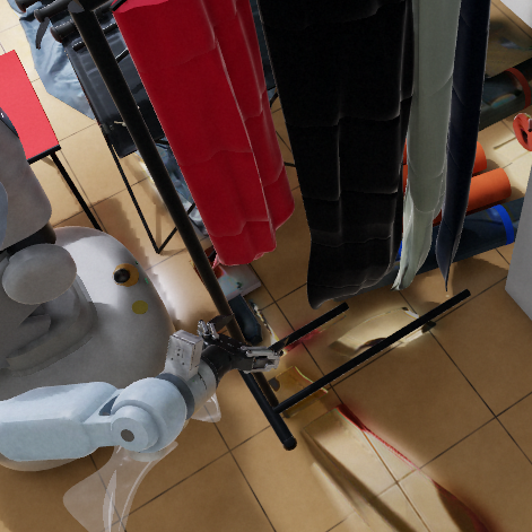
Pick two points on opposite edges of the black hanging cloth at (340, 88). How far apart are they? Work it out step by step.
Physical size ≈ 23.7 cm
Edge pixels: (279, 99), (414, 75)
Size in the image = sqrt((414 - 279)^2 + (99 - 75)^2) = 137 px
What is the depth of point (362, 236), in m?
1.663
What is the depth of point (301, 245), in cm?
218.1
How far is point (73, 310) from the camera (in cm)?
172.6
